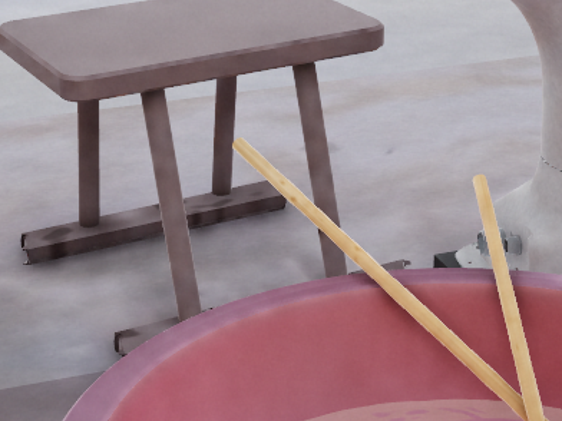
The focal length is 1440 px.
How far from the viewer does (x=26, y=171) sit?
1563 millimetres

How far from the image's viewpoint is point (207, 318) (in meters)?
0.94

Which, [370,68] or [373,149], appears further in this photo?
[370,68]

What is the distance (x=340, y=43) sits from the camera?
4.034ft

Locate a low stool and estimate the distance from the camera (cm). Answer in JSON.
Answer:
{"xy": [88, 60], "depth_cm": 116.5}

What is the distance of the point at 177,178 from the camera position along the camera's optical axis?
3.872ft

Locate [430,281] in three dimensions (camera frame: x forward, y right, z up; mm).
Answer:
(989, 103, -49)

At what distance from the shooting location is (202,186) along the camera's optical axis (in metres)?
1.51

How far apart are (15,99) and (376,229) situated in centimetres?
59.9

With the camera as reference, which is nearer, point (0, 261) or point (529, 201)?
point (529, 201)

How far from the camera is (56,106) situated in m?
1.77

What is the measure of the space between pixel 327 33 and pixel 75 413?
1.654ft

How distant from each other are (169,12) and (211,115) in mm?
430

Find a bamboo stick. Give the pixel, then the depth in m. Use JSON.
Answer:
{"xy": [516, 347], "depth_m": 0.926}

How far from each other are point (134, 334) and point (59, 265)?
7.54 inches

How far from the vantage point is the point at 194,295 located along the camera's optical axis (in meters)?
1.19

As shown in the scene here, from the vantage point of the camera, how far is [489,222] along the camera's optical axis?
1019 mm

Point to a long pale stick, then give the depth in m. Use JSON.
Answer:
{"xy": [258, 161], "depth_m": 1.045}

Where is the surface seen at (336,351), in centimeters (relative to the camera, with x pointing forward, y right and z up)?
(97.8, 3.7, -9.6)

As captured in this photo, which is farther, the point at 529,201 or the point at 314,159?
the point at 314,159
